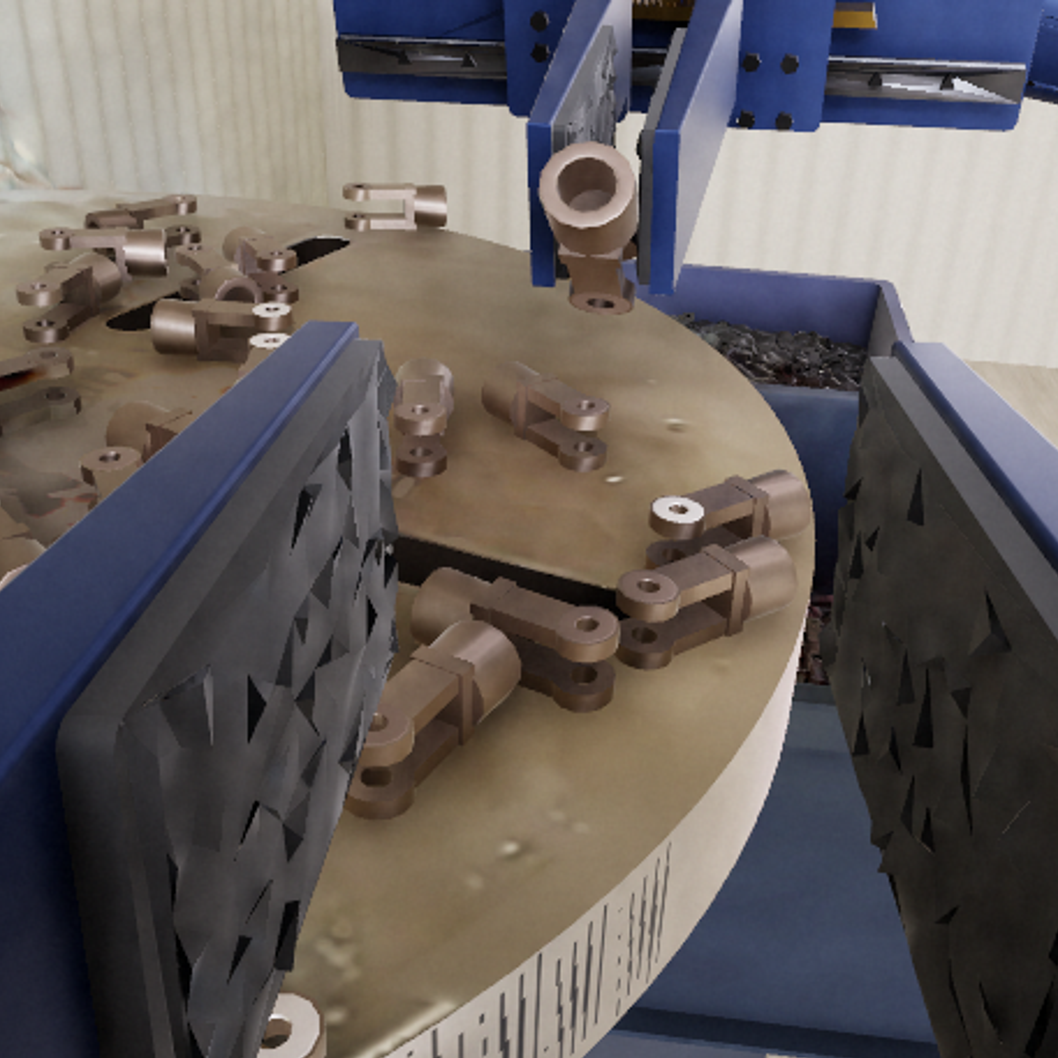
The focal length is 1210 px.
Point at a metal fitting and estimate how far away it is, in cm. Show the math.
Pixel: (607, 197)
Edge pixels: (551, 228), (636, 228)
Apparent size = 636 - 551 = 85 px
Physical size: about 1.2 cm
Distance = focal length * physical size / apparent size = 1210 * 1.2 / 85 = 17.1 cm
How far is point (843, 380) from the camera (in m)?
1.047
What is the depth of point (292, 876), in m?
0.064
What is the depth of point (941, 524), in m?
0.063
